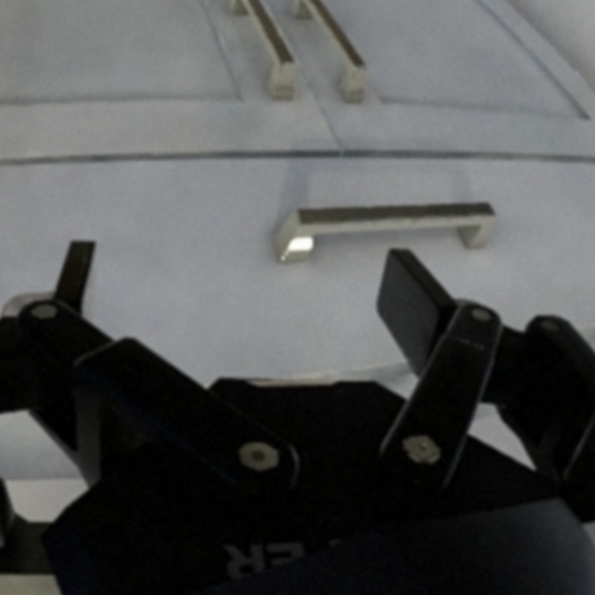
**Question:** What's the camera's distance to the surface at <177, 442>? Report lengths in metres.
**Answer:** around 0.079 meters

**Question:** distance camera the surface at <288, 245>
Report lengths in metres.
**Answer:** around 0.307 meters

**Question:** Looking at this photo, what's the depth of the surface at <449, 181>? Report lengths in metres.
**Answer:** around 0.402 meters

**Question:** Give the depth of the surface at <74, 435> relative to the camera. Report lengths in metres.
**Answer:** around 0.108 meters

**Question:** Compared with the surface at <311, 74>, is the surface at <238, 299> closer to the camera?
**Answer:** yes

**Question:** Tell me how far into the scene the surface at <404, 143> sits, measured from the camera. Report lengths in metres.
**Answer:** around 0.414 meters

